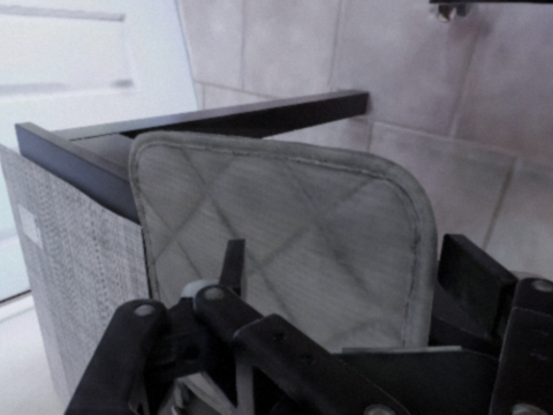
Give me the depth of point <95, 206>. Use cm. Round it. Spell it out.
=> thirty-five centimetres
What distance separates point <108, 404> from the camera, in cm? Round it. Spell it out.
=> eight centimetres
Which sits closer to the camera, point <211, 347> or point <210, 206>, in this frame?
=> point <211, 347>
